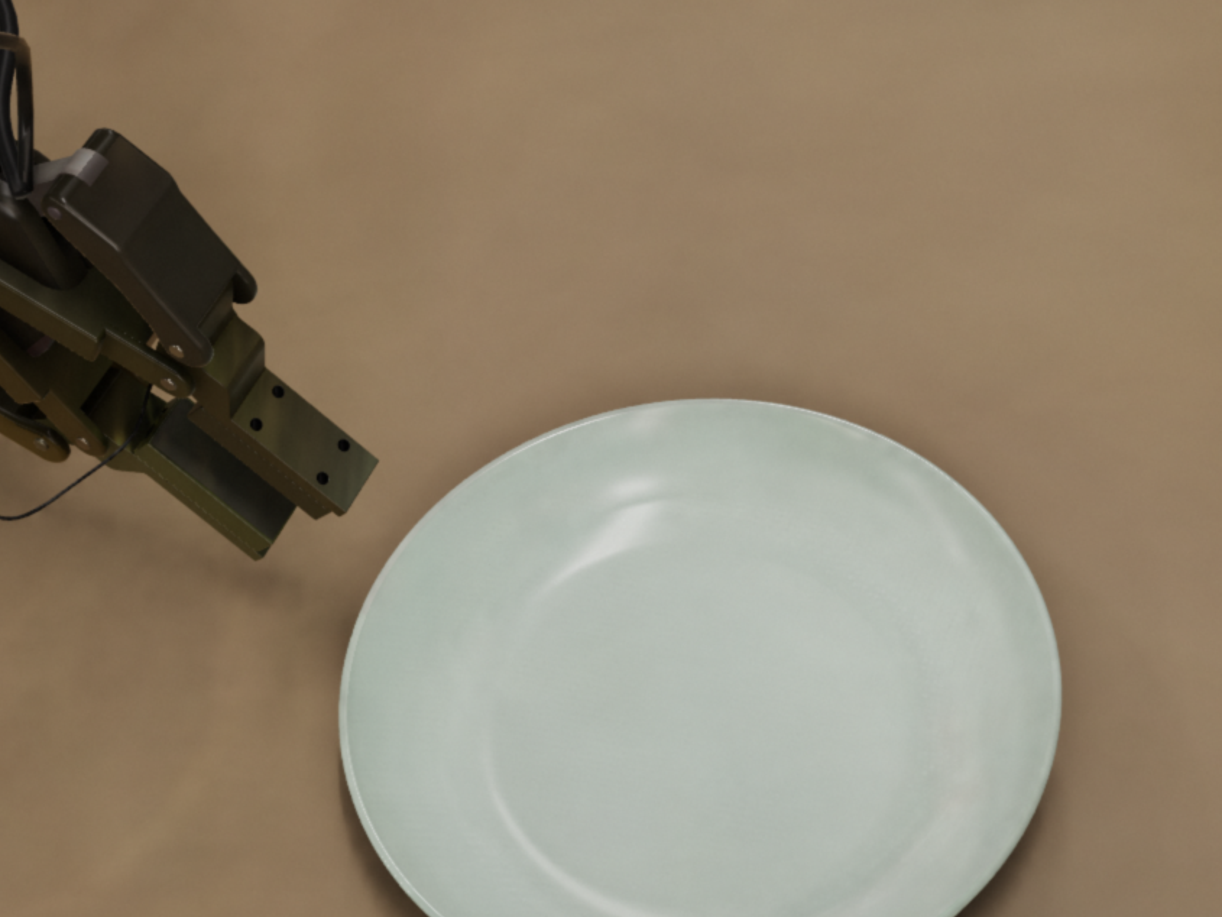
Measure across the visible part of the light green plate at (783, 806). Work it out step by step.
Physical span ~ 19.9 cm
Edges: (338, 706), (1061, 706)
Span in the image = 1061 - 338 = 723 px
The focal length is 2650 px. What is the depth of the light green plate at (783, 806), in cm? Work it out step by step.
Distance = focal length * physical span / span in the image = 2650 * 19.9 / 723 = 72.9 cm
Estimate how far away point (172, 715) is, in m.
0.765
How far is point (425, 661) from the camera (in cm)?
75.4
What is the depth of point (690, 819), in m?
0.726
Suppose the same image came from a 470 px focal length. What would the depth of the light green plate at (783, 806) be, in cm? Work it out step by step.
Distance = focal length * physical span / span in the image = 470 * 19.9 / 723 = 12.9 cm
